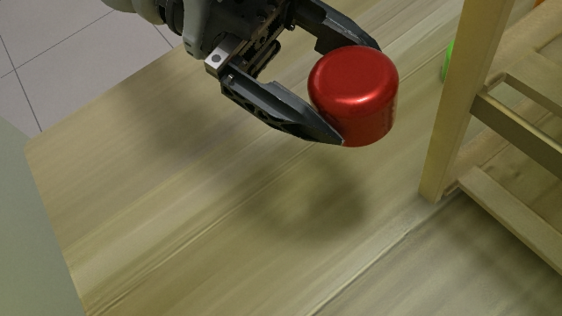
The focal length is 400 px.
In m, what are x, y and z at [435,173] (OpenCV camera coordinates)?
(0.119, 0.012, 0.313)

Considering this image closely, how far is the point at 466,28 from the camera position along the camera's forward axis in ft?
0.638

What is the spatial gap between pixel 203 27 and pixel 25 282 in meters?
0.349

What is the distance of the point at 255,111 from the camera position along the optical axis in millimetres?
236

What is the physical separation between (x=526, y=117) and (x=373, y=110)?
0.220 meters

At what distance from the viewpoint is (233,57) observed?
0.230 meters

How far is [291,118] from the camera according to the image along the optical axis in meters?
0.225

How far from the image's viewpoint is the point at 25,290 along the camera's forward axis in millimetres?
405

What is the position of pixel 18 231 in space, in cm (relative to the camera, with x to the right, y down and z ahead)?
(-30.3, 8.5, 46.6)

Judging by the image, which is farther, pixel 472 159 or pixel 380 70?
pixel 472 159

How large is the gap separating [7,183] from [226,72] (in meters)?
0.436

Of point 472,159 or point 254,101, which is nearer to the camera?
point 254,101

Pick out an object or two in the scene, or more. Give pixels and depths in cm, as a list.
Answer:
- red cylinder [362, 129]: 22.7 cm

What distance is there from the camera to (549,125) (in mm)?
351

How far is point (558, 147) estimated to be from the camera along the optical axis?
7.83 inches

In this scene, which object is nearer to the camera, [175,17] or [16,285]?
[175,17]

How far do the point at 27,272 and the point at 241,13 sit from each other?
1.251 ft

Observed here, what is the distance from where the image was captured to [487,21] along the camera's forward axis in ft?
0.594
